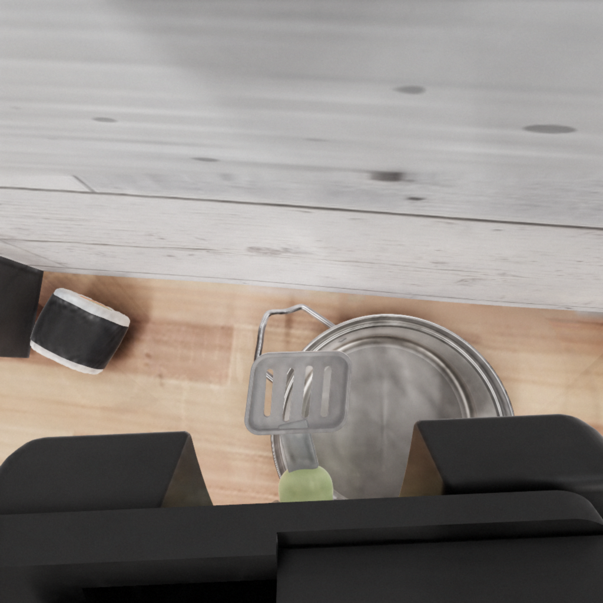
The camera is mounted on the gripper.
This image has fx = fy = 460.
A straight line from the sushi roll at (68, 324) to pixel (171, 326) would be 4.6 centimetres long.
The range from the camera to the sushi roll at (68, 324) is 19.6 centimetres.
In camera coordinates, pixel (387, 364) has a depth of 21.4 centimetres.
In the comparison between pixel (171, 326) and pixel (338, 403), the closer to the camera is pixel (338, 403).
